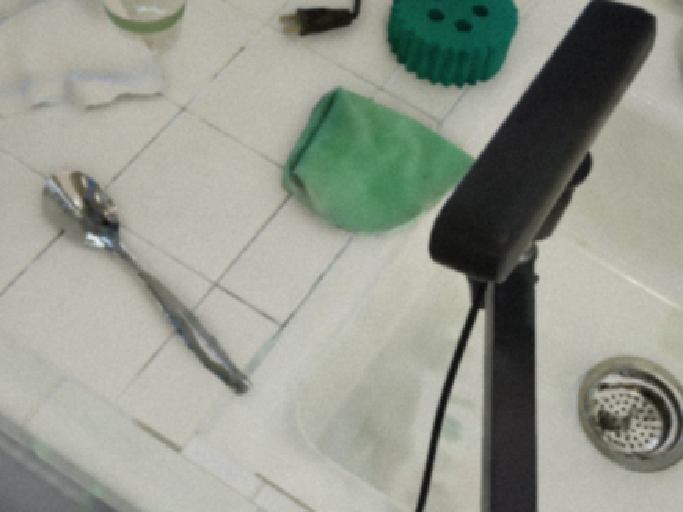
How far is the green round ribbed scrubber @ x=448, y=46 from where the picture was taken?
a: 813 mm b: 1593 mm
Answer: a: 813 mm
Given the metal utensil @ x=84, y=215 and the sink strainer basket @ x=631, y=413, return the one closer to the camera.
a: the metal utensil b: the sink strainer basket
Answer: a: the metal utensil
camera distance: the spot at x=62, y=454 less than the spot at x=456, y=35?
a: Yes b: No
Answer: a: Yes
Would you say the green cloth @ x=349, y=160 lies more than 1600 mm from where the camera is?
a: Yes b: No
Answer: b: No
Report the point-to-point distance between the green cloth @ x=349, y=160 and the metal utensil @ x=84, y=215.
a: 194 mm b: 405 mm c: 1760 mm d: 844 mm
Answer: a: 194 mm
